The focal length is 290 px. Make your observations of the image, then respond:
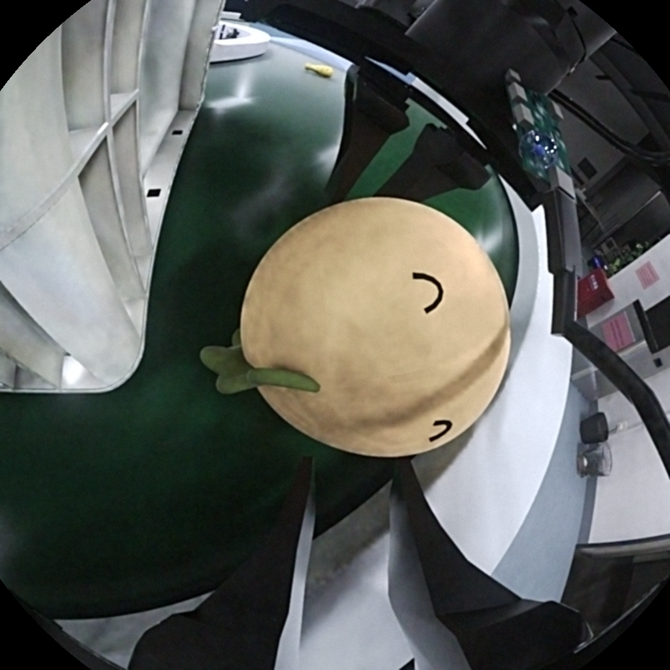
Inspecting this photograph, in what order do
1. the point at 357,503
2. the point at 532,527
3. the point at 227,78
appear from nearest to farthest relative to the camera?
the point at 357,503, the point at 227,78, the point at 532,527

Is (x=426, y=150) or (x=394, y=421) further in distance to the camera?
(x=426, y=150)

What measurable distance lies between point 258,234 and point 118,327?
10.3 cm

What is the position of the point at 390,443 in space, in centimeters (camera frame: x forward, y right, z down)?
(6.5, 1.3, 2.6)

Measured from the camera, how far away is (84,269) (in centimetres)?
4.5

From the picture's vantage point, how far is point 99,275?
0.169ft

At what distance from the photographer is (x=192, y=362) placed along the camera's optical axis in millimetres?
112

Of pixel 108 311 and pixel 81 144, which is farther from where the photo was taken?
pixel 108 311

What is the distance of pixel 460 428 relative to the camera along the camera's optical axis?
0.219 feet

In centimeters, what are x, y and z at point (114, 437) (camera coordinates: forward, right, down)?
(8.5, -8.8, 4.1)

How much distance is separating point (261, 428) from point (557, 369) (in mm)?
193

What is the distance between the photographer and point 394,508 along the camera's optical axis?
0.073 meters

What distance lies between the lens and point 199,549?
80 mm

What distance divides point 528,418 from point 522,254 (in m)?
0.237

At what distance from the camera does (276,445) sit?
0.111m

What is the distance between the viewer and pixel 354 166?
10.3 cm

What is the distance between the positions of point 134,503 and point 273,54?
2.355 feet

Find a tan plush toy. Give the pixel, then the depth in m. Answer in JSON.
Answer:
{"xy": [399, 373], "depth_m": 0.054}
